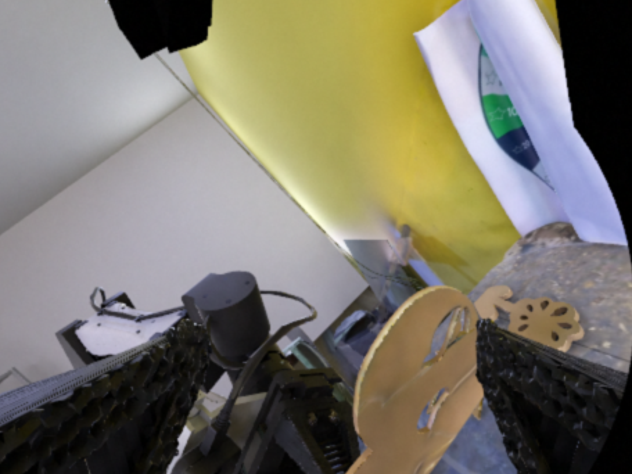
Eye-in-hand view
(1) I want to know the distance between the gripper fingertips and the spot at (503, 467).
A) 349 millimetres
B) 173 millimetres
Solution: A
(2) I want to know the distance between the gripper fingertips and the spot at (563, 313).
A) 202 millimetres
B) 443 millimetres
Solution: B
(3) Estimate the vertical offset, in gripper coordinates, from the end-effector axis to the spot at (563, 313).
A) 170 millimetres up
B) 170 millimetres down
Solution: B
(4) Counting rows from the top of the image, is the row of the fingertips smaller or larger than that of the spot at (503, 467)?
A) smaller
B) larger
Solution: A
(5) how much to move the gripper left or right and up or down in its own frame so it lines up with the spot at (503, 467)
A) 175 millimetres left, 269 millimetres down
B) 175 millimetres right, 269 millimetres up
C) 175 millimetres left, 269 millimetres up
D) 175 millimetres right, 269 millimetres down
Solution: D
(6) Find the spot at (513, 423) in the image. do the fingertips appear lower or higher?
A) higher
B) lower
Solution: A
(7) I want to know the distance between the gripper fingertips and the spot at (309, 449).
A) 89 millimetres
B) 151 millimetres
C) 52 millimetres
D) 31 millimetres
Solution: B
